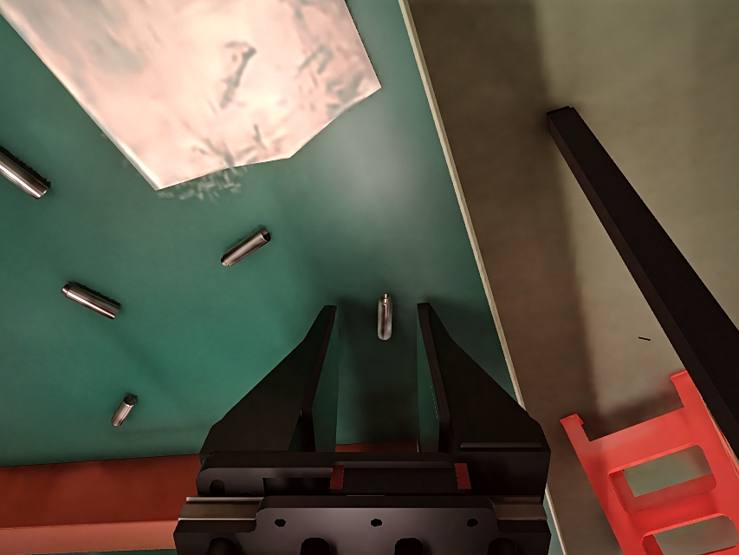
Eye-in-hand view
Measured in 3D, the distance from the red plastic stool located at <621, 508> to the small metal cylinder located at <382, 316> is 1259 millimetres.
Of the surface at <612, 3> and the surface at <13, 370>, the one with the larger depth is the surface at <612, 3>.
Looking at the surface at <500, 193> and the small metal cylinder located at <382, 316>, the camera sits closer to the small metal cylinder located at <382, 316>.
The depth of the red plastic stool located at <621, 508> exceeds that of the surface at <407, 519> by 1089 millimetres.
Weighing the surface at <600, 81> against the surface at <298, 490> for camera distance, the nearer is the surface at <298, 490>.
The range from the camera to the surface at <713, 245> is 1054 millimetres.
